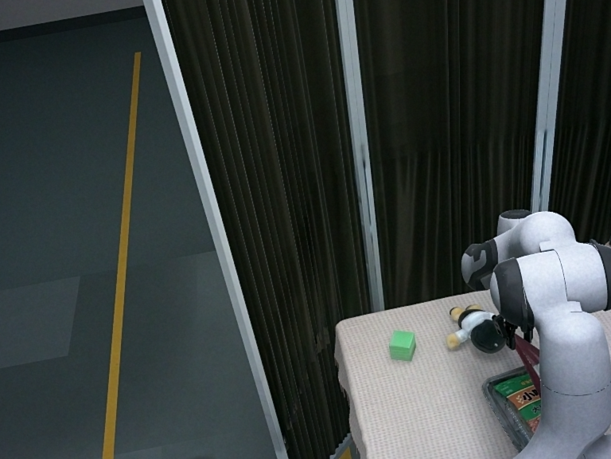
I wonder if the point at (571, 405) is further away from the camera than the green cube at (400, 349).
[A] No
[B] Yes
[A] No
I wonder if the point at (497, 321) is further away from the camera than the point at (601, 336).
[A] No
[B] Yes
[B] Yes
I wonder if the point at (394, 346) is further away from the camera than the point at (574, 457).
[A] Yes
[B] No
[A] Yes
